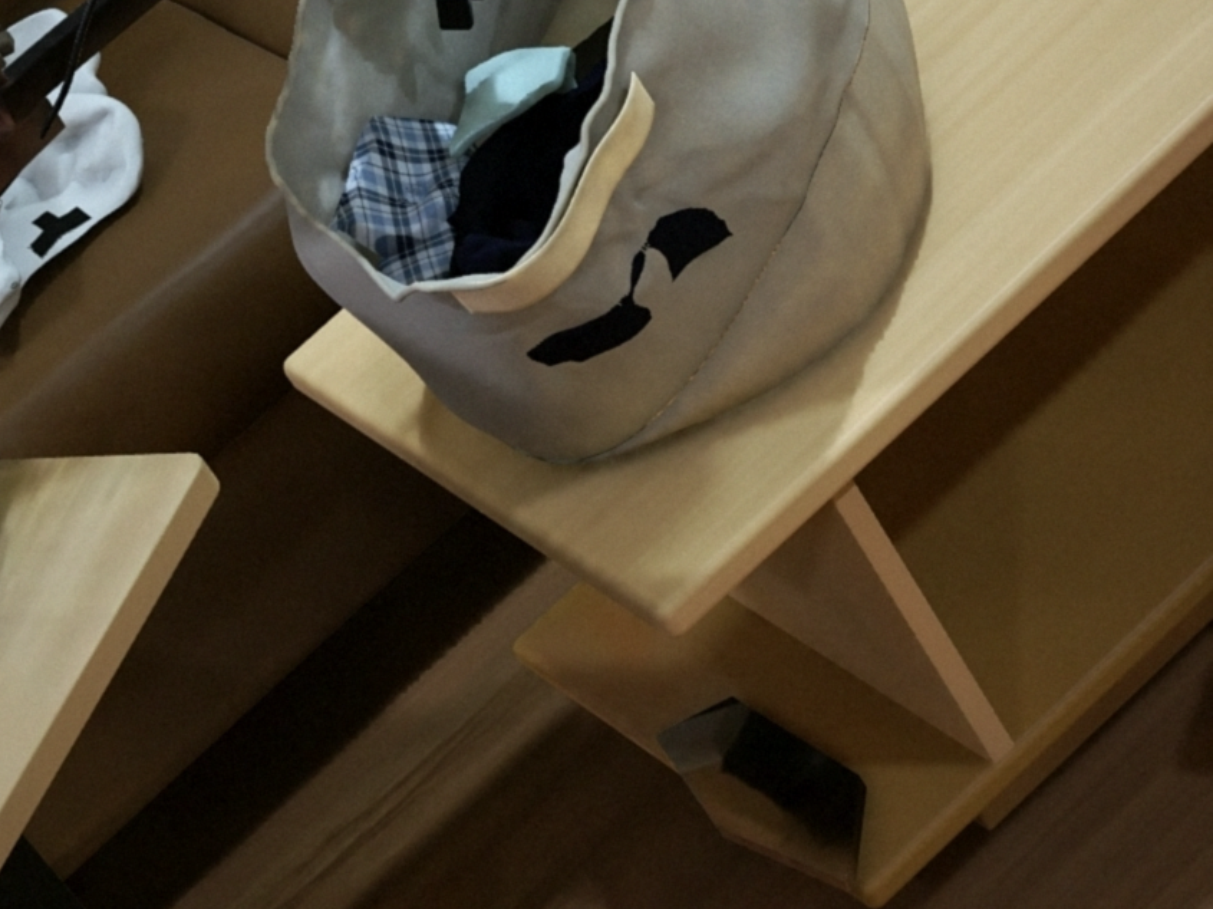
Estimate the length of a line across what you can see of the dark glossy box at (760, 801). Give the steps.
Actual span ≈ 9.0 cm
Endpoints: (735, 842), (801, 738)
Apparent span = √((801 - 735)² + (842 - 738)²) = 123 px
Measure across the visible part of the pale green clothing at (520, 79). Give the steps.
Actual span ≈ 8.7 cm
Endpoints: (461, 116), (571, 49)
Apparent span = √((571 - 461)² + (116 - 49)²) = 129 px
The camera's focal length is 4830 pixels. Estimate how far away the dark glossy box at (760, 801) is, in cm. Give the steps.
Depth = focal length · actual span / apparent span = 4830 · 9.0 / 123 = 353.4 cm
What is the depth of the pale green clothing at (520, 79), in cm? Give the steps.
Depth = focal length · actual span / apparent span = 4830 · 8.7 / 129 = 325.7 cm
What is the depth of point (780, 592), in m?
3.418
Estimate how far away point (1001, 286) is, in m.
3.129
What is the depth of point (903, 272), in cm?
318.9
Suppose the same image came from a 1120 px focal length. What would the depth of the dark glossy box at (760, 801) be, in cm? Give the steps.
Depth = focal length · actual span / apparent span = 1120 · 9.0 / 123 = 82.0 cm
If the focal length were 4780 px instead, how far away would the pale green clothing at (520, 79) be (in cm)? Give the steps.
Depth = focal length · actual span / apparent span = 4780 · 8.7 / 129 = 322.4 cm
